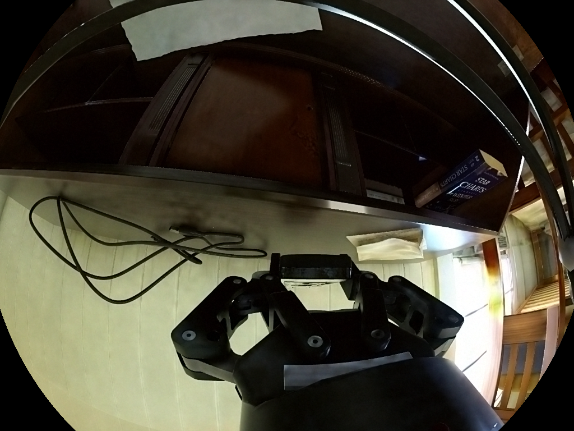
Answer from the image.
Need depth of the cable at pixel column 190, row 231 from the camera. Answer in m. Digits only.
0.230
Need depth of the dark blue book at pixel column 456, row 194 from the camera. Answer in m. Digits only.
0.305
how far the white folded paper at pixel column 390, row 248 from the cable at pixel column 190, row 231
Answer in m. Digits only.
0.286
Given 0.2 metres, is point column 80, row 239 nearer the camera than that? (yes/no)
no
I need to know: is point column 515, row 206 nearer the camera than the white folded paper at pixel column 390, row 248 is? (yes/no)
no
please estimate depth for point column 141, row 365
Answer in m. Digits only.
0.280
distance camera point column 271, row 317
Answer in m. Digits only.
0.096
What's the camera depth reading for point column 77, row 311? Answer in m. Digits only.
0.266
